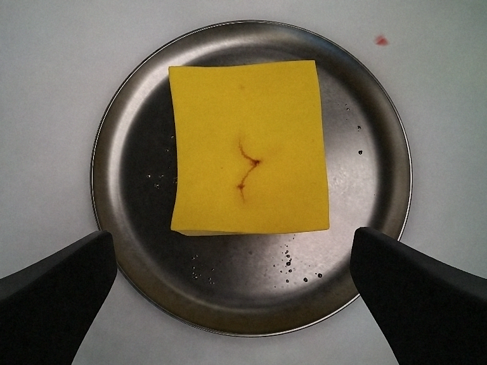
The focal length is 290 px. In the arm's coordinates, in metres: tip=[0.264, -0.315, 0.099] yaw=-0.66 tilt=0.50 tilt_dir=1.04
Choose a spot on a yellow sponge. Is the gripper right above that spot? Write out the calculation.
Yellow sponge: at (252, 149)
Where the gripper would land: (242, 238)
Offset right in the image ≈ 0.008 m
Offset up in the image ≈ 0.061 m
Image right, in the arm's axes = (cos(yaw), sin(yaw)) = (cos(-0.66), sin(-0.66)) = (0.790, -0.613)
Image up, in the arm's axes = (-sin(yaw), cos(yaw)) = (0.613, 0.790)
Move = offset right * image right + offset up * image up = 0.008 * (0.790, -0.613) + 0.061 * (0.613, 0.790) = (0.044, 0.043) m
Target = tip + move = (0.264, -0.315) + (0.044, 0.043) = (0.308, -0.272) m
Distance to move = sqrt(0.044^2 + 0.043^2) = 0.062 m
Lined up (within 0.02 m)? 0.062 >= 0.02, so no
